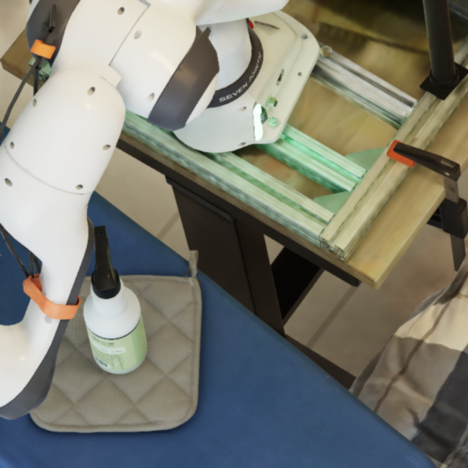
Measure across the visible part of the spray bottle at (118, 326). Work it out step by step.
Real size ≈ 6.7 cm
Edges: (87, 332), (143, 322)
Size in the image = √((143 − 87)² + (332 − 322)²) = 57 px
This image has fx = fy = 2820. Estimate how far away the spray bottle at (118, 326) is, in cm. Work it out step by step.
Depth = focal length × real size / size in the image = 2820 × 6.7 / 57 = 331.5 cm
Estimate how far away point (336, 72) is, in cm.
369.6
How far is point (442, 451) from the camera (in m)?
3.59
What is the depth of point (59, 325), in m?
3.12
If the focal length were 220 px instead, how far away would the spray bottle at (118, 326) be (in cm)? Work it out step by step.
Depth = focal length × real size / size in the image = 220 × 6.7 / 57 = 25.9 cm
